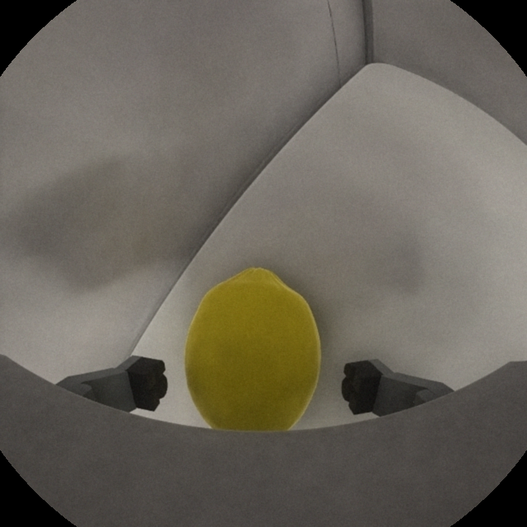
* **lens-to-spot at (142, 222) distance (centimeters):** 11.8
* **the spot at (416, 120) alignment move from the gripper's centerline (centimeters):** 13.8 right; 17.2 up
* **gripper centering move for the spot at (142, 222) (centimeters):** 6.7 left; 7.3 up
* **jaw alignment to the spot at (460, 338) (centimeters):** 12.8 right; 0.2 up
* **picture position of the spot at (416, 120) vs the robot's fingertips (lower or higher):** higher
